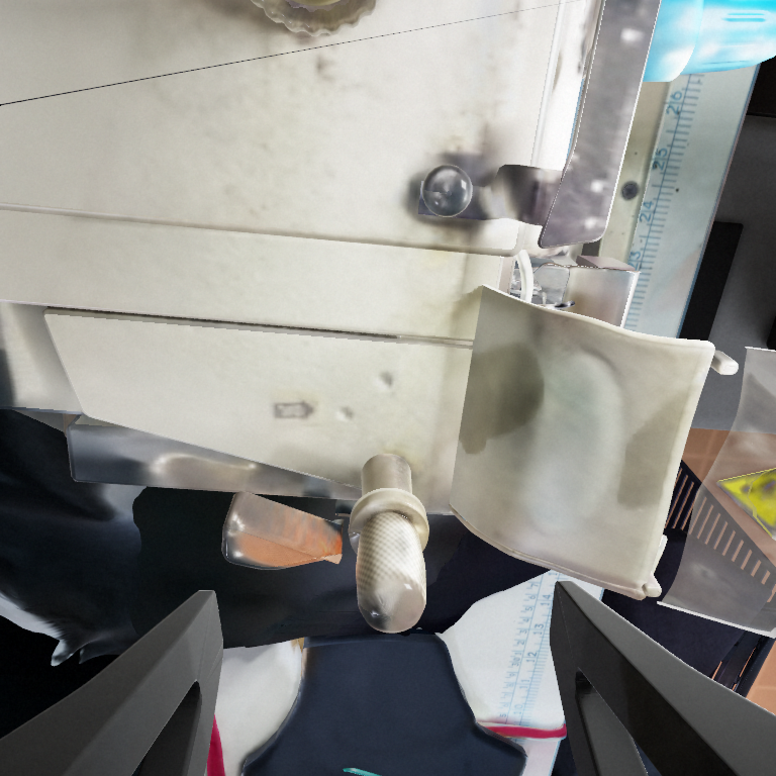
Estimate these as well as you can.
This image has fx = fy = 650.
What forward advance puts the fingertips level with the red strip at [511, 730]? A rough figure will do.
10 in
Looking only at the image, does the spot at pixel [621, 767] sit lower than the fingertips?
yep
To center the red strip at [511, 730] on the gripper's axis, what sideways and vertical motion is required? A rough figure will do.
4 in right, then 13 in down
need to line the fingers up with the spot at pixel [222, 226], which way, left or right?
left
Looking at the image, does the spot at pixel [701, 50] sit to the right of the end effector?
yep
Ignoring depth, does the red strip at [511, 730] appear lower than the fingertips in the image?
yep
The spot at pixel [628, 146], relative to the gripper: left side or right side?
right
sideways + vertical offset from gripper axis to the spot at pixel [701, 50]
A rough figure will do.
3 in right, then 4 in up
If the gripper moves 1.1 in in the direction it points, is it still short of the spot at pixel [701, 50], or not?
yep
